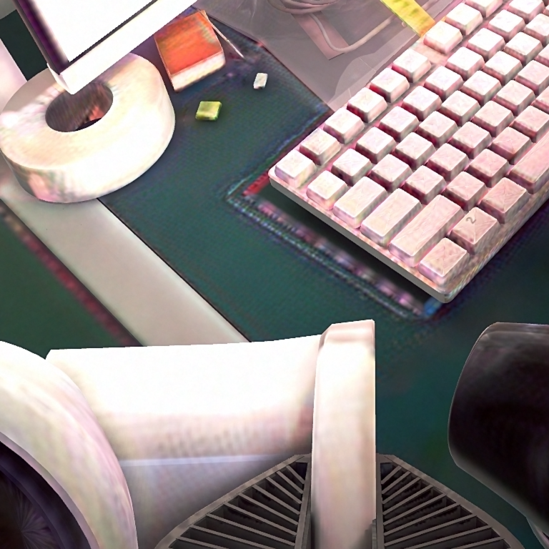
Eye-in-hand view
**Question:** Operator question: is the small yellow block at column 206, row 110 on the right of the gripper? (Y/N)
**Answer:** N

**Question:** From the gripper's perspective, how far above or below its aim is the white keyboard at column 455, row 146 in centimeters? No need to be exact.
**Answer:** up: 4cm

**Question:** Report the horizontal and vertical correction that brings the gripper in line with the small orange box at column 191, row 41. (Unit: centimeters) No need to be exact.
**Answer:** left: 10cm, then up: 10cm

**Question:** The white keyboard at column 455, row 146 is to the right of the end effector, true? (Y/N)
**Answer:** Y

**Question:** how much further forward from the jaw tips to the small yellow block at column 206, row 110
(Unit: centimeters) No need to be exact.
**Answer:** around 38cm

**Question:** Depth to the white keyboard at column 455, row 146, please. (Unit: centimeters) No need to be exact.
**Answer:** around 46cm

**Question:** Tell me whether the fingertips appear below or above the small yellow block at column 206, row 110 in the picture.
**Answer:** below

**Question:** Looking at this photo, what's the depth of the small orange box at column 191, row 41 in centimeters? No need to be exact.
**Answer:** around 55cm

